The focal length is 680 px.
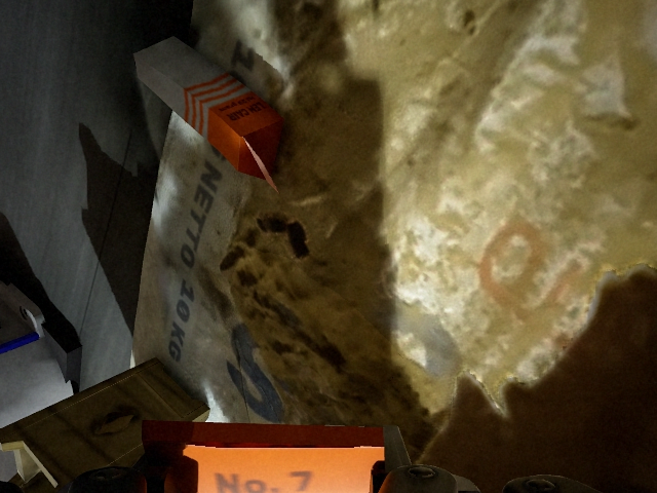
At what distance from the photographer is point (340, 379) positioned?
418 mm

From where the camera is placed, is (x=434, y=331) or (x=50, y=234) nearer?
(x=434, y=331)

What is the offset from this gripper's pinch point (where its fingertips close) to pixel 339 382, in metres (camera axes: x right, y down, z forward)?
(0.017, 0.032, 0.260)

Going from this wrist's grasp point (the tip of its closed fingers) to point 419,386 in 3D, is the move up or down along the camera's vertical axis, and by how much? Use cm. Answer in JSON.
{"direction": "down", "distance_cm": 2.8}

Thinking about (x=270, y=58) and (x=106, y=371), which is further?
(x=106, y=371)

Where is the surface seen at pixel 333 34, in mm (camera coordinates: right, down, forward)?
(2, -106, 343)

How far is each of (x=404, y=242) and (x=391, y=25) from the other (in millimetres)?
108

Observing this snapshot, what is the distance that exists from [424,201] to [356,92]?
0.212 feet

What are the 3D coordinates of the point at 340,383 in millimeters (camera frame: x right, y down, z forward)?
(7, 84, 420)

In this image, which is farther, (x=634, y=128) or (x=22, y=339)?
(x=22, y=339)

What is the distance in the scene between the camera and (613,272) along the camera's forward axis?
0.949 feet

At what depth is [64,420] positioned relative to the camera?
50.7cm

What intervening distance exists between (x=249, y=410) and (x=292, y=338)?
4.10 inches

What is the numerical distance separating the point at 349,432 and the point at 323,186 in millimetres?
270

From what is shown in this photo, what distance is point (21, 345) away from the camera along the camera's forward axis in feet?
2.26

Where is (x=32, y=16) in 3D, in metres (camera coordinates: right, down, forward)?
(-0.234, -0.181, 0.539)

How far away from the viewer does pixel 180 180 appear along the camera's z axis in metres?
0.47

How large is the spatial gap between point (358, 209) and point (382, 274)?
0.125 ft

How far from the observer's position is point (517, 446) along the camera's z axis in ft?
1.18

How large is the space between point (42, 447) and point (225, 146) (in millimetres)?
265

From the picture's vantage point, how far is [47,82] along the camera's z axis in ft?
1.83

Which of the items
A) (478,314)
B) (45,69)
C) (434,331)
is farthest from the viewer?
(45,69)

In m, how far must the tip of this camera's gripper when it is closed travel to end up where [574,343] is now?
0.20

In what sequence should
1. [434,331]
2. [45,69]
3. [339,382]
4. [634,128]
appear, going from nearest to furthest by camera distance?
[634,128], [434,331], [339,382], [45,69]

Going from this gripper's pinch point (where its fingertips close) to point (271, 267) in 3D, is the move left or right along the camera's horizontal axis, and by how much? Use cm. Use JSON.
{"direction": "left", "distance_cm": 2.5}

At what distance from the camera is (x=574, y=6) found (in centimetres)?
26.0

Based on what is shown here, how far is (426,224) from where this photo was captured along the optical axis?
0.34 m
